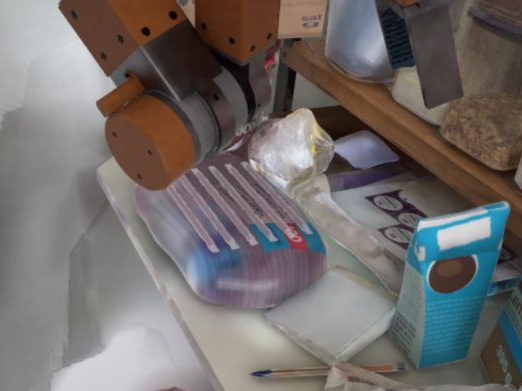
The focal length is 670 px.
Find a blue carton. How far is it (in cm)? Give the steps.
Location: (435, 324)
Edges: (418, 368), (465, 210)
Size in the image = √((465 − 418)² + (368 − 210)²) = 165 px
Physical size ≈ 15.7 cm
Distance = focal length × physical size ÷ size in the image = 670 × 15.7 ÷ 165 = 63.8 cm
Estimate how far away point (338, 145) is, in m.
0.91
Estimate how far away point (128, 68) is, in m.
0.47
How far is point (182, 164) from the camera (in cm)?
45.1
